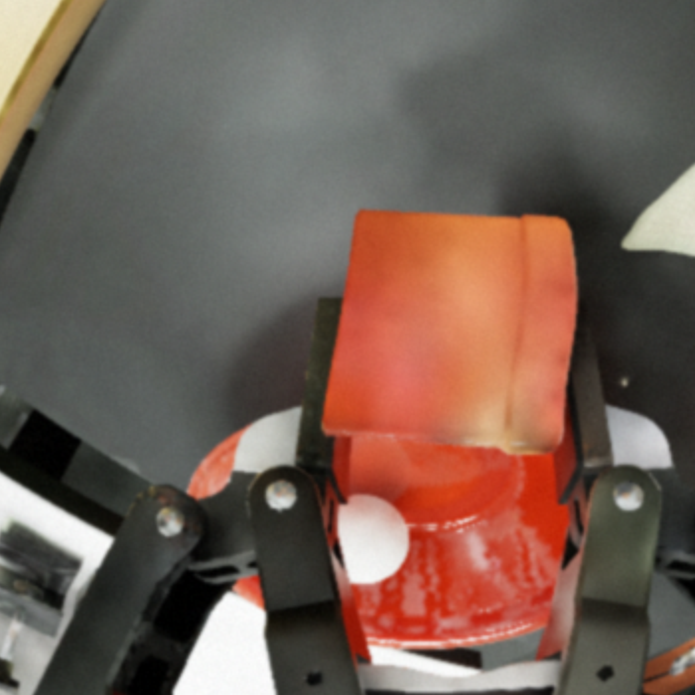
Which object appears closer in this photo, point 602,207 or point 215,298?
point 602,207

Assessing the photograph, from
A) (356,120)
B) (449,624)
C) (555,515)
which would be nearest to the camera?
(356,120)

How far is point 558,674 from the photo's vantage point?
0.252 ft

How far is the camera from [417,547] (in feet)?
0.937

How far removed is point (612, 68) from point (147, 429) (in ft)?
0.773

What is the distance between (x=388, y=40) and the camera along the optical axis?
153 mm

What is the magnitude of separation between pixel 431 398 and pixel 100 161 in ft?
0.479

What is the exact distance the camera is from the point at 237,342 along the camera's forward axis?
0.228 metres

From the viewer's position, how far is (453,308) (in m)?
0.109

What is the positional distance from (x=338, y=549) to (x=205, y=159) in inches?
4.96

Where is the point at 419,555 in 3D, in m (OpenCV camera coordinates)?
(0.032, 0.101, 0.285)

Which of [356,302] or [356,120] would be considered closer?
[356,302]

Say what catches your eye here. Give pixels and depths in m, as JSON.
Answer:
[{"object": "red toy block", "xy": [491, 308], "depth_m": 0.108}]

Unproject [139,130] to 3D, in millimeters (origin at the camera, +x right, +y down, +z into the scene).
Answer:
(-68, -66, 179)

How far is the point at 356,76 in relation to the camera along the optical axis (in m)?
0.160

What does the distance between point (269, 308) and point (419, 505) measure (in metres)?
0.120

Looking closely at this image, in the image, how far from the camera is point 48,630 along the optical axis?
526 mm

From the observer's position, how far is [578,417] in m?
0.102
